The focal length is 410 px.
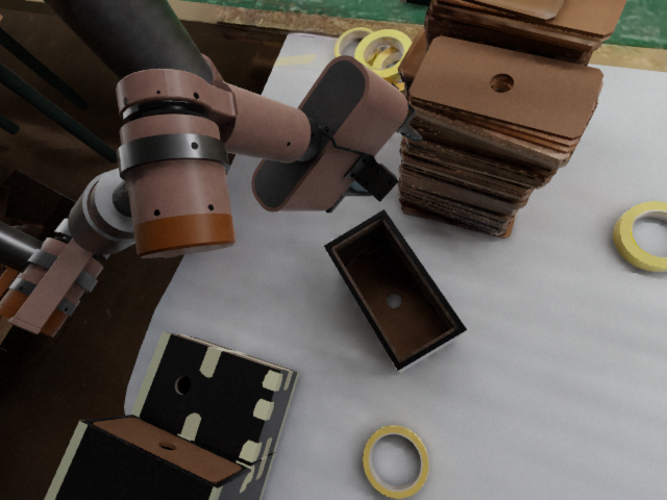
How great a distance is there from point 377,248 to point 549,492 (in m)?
0.442

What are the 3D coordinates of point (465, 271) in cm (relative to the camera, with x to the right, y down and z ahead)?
(22.6, 3.7, 70.8)

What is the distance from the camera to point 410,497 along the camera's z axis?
24.51 inches

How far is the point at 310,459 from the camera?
66.3 cm

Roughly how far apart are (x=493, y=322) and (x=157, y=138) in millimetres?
613

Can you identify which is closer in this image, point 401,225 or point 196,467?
point 196,467

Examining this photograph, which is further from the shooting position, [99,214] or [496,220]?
[496,220]

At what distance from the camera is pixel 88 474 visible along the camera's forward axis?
50.2 centimetres

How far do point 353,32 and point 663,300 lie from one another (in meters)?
0.753

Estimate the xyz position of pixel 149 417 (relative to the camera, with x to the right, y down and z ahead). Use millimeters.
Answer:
(-282, 256, 621)

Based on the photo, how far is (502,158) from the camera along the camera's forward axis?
1.697ft

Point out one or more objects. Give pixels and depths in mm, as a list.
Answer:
- brown panel [566,94]: 453 mm
- stack panel [508,139]: 466 mm
- taped black box [237,382]: 612 mm

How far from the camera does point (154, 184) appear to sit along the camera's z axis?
0.206 meters

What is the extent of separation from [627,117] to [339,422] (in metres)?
0.732

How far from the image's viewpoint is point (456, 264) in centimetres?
71.5

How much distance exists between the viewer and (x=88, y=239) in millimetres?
343

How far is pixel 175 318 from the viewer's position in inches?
30.73

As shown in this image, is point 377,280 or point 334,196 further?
point 377,280
